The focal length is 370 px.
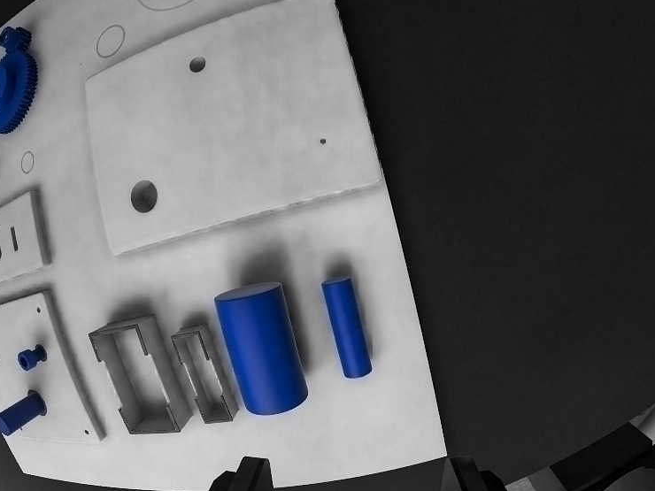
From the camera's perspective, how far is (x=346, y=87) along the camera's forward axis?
162 mm

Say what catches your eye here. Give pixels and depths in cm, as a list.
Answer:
- blue thick cylinder (251, 321): 15.6 cm
- blue thin cylinder (342, 329): 17.3 cm

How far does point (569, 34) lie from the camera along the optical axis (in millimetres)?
168

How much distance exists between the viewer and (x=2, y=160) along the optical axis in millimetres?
195

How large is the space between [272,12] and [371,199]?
10.9cm

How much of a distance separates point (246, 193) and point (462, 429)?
18.3 centimetres

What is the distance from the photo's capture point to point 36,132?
7.51 inches

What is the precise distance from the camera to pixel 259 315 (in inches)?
6.20

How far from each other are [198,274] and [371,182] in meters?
0.102

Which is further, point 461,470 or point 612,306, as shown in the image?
point 612,306

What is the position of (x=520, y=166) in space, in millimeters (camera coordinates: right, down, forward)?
(104, -43, 179)

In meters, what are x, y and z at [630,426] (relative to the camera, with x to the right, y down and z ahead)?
(0.421, 0.266, 0.354)

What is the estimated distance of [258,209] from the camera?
0.171 m

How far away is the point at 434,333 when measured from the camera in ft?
0.629

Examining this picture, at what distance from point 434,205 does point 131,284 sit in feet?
0.573

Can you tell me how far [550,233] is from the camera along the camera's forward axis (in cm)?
18.2

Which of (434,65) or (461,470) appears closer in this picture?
(461,470)

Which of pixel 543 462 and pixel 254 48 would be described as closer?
pixel 254 48
